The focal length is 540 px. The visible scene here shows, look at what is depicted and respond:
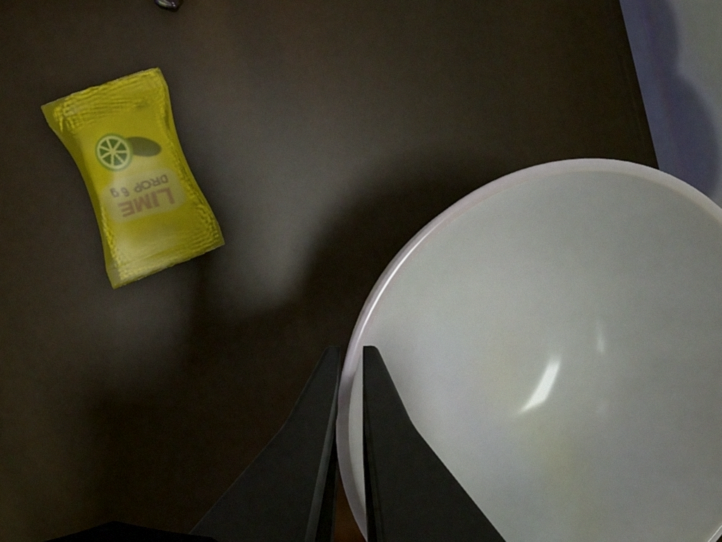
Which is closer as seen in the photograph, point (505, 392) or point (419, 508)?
point (419, 508)

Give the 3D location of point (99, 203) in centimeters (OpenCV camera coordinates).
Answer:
(-8.1, -2.1, 16.8)

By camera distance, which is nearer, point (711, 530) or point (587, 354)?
point (711, 530)

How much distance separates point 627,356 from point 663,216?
0.054 metres

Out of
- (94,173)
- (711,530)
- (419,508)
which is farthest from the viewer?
(94,173)

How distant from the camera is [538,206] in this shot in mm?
149

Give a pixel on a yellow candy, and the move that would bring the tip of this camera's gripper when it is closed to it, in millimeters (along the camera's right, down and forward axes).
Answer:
[130, 155], offset (-69, -58, 38)

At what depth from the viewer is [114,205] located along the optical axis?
0.169 m

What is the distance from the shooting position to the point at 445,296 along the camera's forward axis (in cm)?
17.1

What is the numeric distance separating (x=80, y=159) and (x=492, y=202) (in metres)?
0.125

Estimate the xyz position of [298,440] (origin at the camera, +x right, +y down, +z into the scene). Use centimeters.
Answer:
(-1.0, 2.8, 8.9)

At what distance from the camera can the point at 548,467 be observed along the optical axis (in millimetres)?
173

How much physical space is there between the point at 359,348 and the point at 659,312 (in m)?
0.101

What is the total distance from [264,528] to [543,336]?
0.434 feet

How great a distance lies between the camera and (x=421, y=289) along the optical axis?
0.166 metres

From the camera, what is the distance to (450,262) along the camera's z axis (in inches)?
6.51

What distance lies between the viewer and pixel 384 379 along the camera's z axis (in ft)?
0.357

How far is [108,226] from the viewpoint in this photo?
0.559 feet
